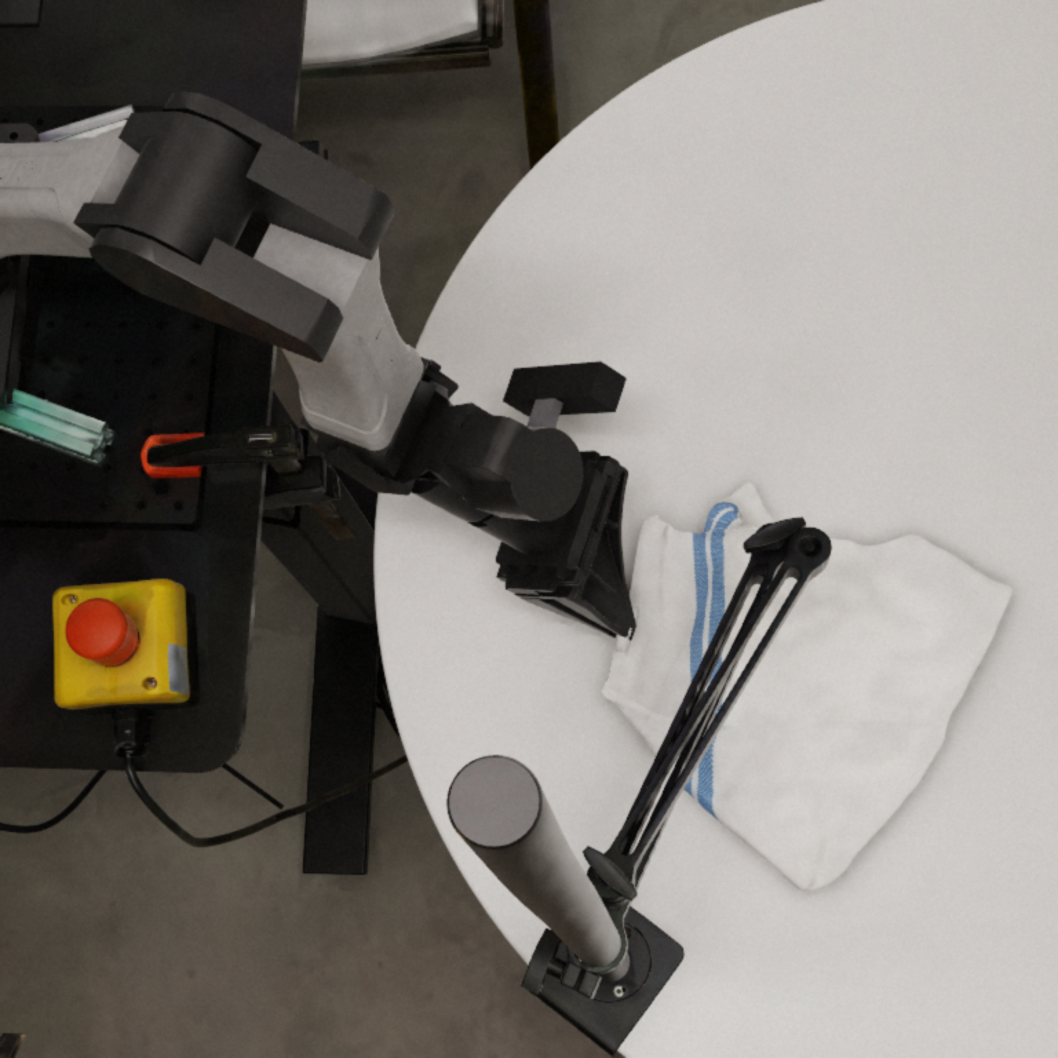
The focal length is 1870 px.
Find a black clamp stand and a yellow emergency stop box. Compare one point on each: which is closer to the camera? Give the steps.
Black clamp stand: pixel (502, 806), depth ~ 52.9 cm
Yellow emergency stop box: pixel (101, 637), depth ~ 110.2 cm
Comparison: 52.9 < 110.2
Closer: black clamp stand
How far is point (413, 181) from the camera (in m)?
2.23
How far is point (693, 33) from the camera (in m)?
2.26
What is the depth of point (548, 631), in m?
1.34
